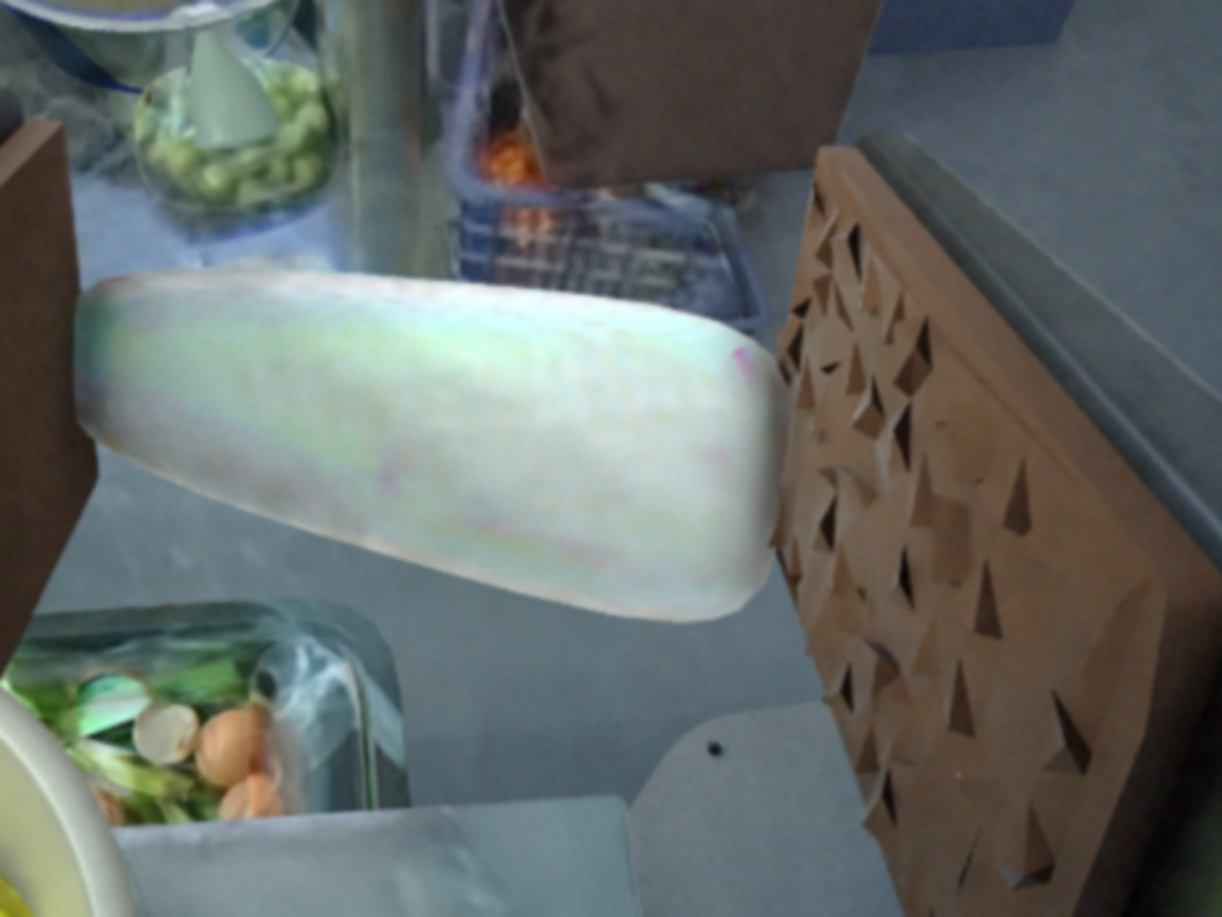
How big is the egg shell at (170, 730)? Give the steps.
Real size ≈ 4.0 cm
Opposite edges: (132, 730), (198, 730)
Apparent size = 198 - 132 = 66 px
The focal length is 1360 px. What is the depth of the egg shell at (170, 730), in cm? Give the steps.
Depth = focal length * real size / apparent size = 1360 * 4.0 / 66 = 82.4 cm
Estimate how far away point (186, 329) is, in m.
0.082
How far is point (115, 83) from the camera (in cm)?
177.8
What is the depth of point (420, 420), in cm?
8.3
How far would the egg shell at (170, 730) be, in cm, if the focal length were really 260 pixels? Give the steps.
Depth = focal length * real size / apparent size = 260 * 4.0 / 66 = 15.8 cm
